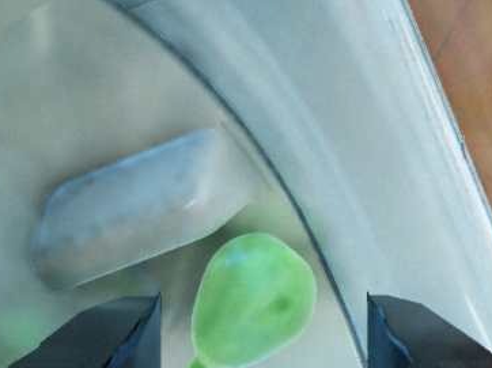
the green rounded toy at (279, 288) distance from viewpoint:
151 mm.
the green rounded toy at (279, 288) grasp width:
35 mm.
